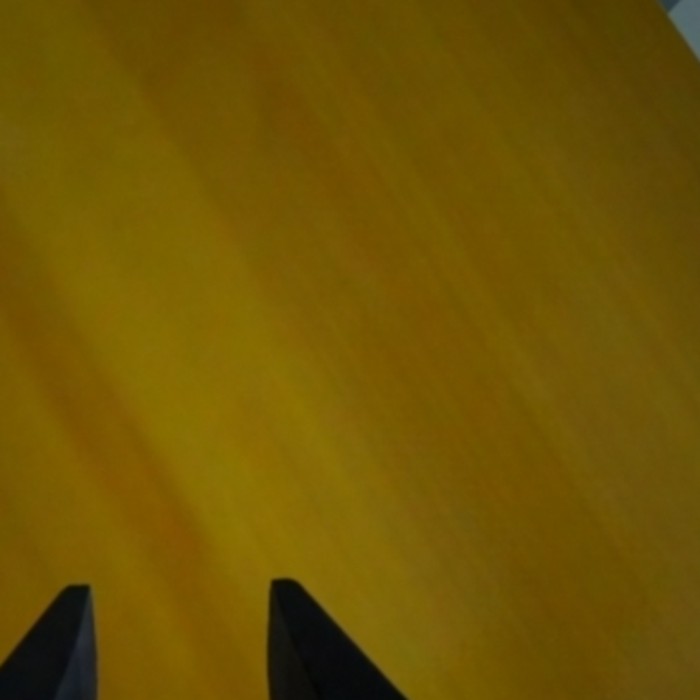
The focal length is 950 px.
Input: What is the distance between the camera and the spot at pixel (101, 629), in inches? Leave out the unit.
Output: 9.8
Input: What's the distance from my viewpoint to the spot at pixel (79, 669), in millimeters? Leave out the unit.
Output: 88
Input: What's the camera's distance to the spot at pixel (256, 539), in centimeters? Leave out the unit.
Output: 26.3
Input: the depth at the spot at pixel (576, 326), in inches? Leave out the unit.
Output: 11.5
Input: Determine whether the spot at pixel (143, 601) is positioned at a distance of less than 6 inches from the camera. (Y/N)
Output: N
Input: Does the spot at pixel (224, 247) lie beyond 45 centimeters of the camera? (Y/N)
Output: N
